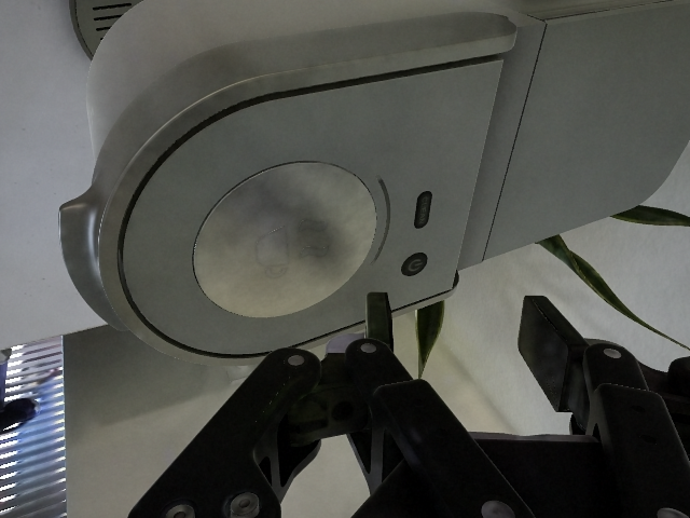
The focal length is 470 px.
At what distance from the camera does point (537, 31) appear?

about 159 millimeters

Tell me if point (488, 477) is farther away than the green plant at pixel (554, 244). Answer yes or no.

no

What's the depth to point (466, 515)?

about 68 millimeters

